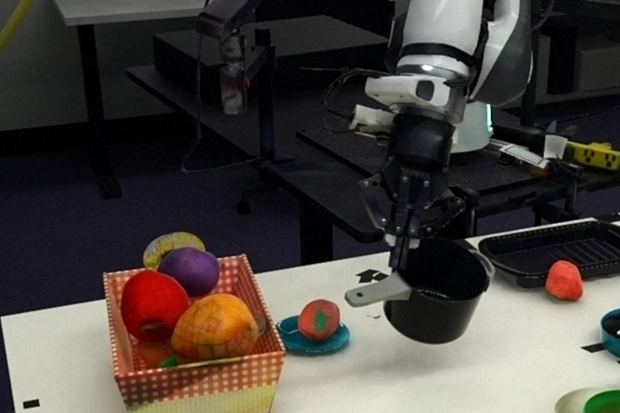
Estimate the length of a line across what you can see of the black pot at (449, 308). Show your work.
Real span ≈ 12.9 cm
Edge pixels: (396, 330), (442, 237)
Span in the image = √((442 − 396)² + (330 − 237)²) = 104 px
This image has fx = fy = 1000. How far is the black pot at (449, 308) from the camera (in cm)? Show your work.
Depth = focal length × real span ÷ span in the image = 1000 × 12.9 ÷ 104 = 124.0 cm
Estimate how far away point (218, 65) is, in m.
2.18
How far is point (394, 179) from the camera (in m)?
1.15
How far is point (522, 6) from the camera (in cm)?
123.8
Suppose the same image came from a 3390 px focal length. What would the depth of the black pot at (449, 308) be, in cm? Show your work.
Depth = focal length × real span ÷ span in the image = 3390 × 12.9 ÷ 104 = 420.5 cm
